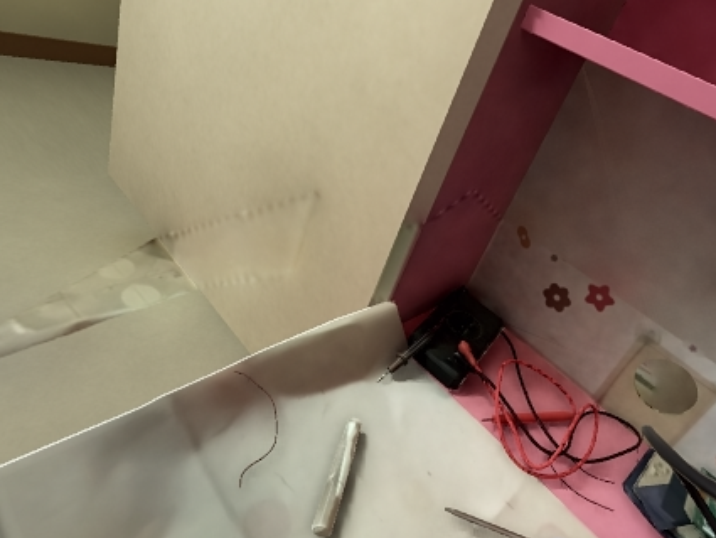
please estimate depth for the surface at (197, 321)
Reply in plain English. The surface at (197, 321) appears at a camera distance of 117.9 cm.
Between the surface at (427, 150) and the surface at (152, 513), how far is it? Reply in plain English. Straight-line distance, the surface at (152, 513) to the surface at (427, 150): 50.3 cm.
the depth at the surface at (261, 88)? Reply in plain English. The surface at (261, 88) is at a depth of 89.2 cm.
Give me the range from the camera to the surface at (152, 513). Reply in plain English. The image puts the surface at (152, 513) at a depth of 30.0 cm.
